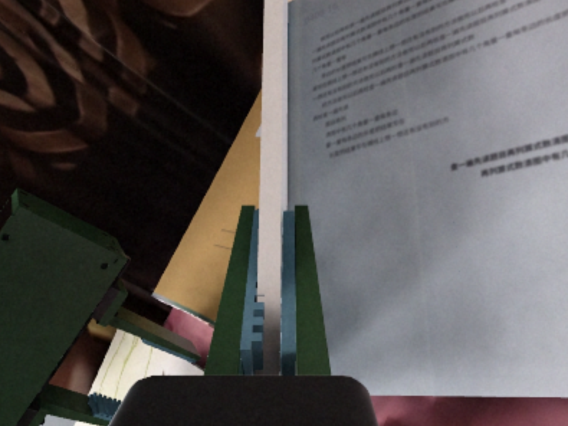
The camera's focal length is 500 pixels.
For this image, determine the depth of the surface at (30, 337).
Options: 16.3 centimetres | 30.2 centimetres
30.2 centimetres
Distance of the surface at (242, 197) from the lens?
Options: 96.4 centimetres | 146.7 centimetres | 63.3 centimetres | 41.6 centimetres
41.6 centimetres
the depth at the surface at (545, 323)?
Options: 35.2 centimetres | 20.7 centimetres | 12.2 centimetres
20.7 centimetres
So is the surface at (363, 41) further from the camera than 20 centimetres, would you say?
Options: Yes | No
Yes
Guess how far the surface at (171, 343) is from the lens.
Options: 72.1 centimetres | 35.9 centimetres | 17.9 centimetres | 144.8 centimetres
35.9 centimetres
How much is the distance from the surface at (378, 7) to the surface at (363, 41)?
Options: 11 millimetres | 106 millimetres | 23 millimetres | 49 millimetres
23 millimetres
